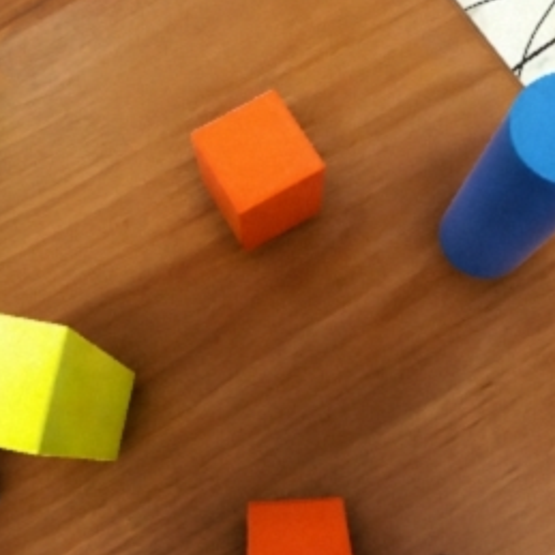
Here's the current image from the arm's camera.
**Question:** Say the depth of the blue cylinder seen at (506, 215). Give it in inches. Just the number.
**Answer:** 6.1

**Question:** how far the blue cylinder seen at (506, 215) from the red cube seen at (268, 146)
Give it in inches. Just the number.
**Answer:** 2.7

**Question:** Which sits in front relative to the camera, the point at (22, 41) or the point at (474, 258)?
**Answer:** point at (474, 258)

